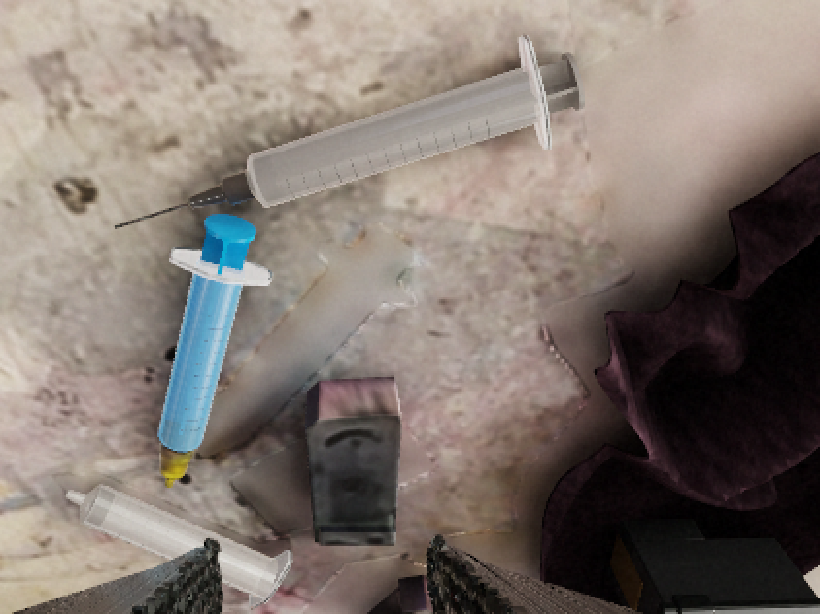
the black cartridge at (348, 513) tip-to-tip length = 58 millimetres
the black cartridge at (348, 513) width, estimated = 30 millimetres
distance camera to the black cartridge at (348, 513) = 252 millimetres
